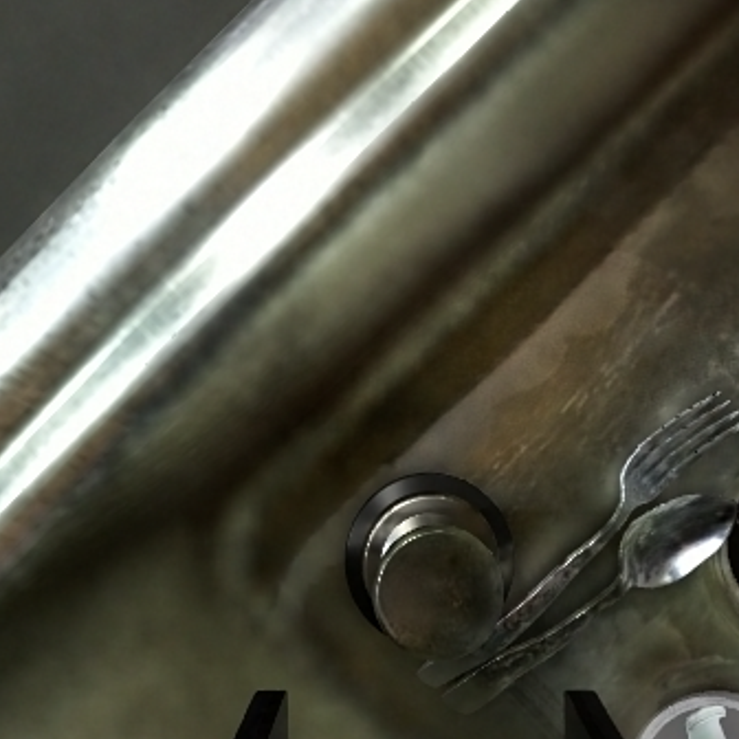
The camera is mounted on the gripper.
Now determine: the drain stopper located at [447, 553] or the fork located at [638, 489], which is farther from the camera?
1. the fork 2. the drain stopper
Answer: 1
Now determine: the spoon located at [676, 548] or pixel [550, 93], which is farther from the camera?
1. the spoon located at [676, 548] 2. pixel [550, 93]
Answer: 1
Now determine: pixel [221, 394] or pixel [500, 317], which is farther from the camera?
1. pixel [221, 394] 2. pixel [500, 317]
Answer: 2
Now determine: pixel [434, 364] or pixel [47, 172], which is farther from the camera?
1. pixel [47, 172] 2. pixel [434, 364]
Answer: 2
